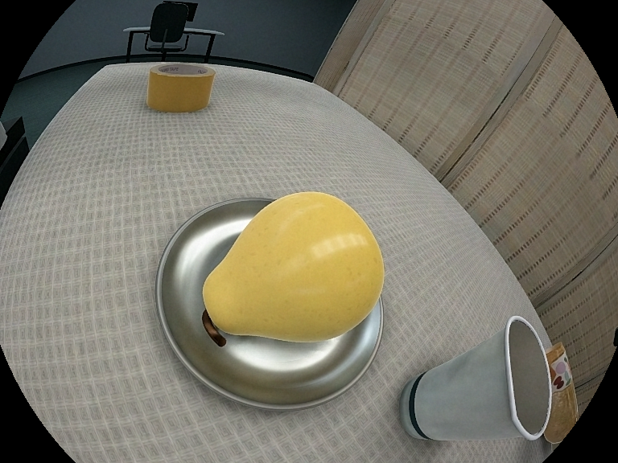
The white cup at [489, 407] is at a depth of 0.05 metres.
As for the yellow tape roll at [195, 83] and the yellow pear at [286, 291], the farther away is the yellow tape roll.
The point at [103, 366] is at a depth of 0.06 metres.
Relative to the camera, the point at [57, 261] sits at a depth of 0.08 metres.
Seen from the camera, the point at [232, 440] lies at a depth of 0.07 metres.
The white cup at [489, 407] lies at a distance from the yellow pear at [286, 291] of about 0.10 metres.
